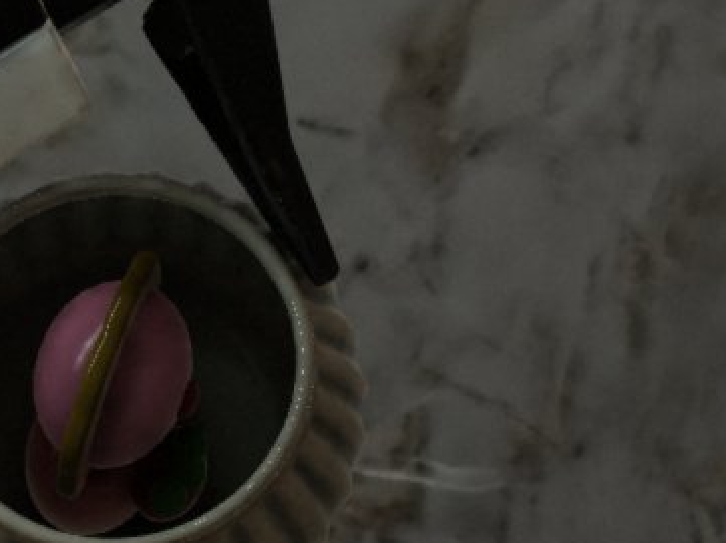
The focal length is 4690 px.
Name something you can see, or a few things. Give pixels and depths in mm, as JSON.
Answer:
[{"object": "small pink toy", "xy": [89, 360], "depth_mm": 1003}]

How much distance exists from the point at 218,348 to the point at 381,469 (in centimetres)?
28.1

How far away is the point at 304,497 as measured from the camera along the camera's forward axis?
100.6 centimetres

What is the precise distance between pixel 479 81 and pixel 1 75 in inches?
19.03

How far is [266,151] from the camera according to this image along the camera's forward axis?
38.99 inches

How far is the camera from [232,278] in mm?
1067

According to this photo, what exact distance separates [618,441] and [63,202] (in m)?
0.371

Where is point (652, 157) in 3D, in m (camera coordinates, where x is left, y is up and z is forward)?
(-0.084, 0.033, 1.368)

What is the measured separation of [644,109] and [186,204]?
38.2 cm

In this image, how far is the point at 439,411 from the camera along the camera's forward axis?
134.8 cm

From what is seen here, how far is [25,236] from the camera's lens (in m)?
1.058

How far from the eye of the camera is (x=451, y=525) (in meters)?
1.341

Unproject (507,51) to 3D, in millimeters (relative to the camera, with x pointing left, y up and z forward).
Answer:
(-42, 64, 1372)

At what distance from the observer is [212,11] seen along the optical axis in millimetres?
979

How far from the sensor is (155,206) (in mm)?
1057
